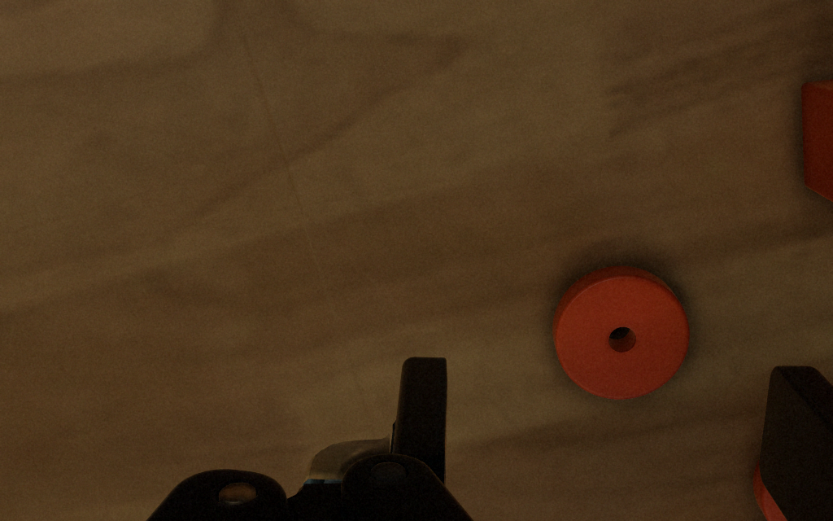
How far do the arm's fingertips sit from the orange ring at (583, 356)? about 97 mm
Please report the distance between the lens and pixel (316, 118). about 262 mm
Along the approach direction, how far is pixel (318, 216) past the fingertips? about 104 mm
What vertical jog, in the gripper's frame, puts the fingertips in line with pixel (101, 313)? down by 24 mm
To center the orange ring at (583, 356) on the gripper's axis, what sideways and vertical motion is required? right by 12 mm, down by 30 mm
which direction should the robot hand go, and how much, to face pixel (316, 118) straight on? left by 62 mm, up by 33 mm
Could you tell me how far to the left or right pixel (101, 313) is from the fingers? left by 127 mm
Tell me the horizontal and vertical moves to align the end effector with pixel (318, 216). left by 63 mm, up by 6 mm
